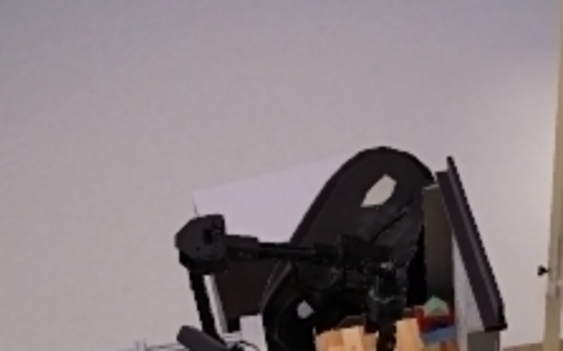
**Question:** how far away is pixel <400, 160> from the camera in this shot
Round it. Write numbers in words.
**Answer:** eight feet

**Question:** how far away is pixel <443, 306> from the camera in this shot
Round it. Write numbers in words.
**Answer:** six feet

**Question:** how far away is pixel <417, 268> from the camera in this shot
Round it. Write numbers in words.
**Answer:** seven feet

**Question:** how far away is pixel <296, 294> from the camera in this shot
Round it. Write numbers in words.
**Answer:** seven feet

**Question:** how far away is pixel <453, 198> from the camera in this shot
Round it. Write numbers in words.
**Answer:** six feet

**Question:** how far away is pixel <331, 279> from the camera in this shot
Round it. Write numbers in words.
**Answer:** seven feet

**Question:** how far away is pixel <478, 253> from the camera in this shot
Round it. Write numbers in words.
**Answer:** five feet

**Question:** In three-dimensional space, how far apart are pixel <400, 160> and pixel <417, 268>? Round it. Write numbers in words.
**Answer:** one foot

